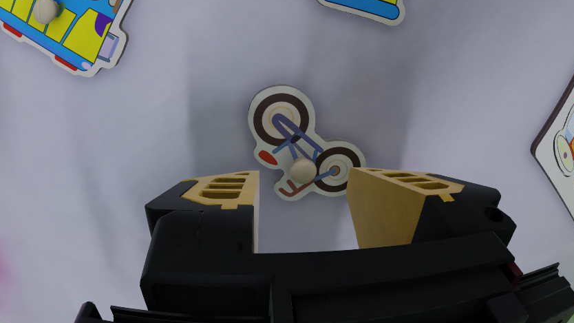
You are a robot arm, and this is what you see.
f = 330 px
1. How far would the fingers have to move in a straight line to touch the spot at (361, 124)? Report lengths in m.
About 0.043 meters.
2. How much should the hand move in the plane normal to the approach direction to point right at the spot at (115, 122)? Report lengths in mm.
The gripper should go 91 millimeters to the left and 20 millimeters up.
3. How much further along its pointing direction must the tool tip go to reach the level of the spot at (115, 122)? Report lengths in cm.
2.4 centimeters.
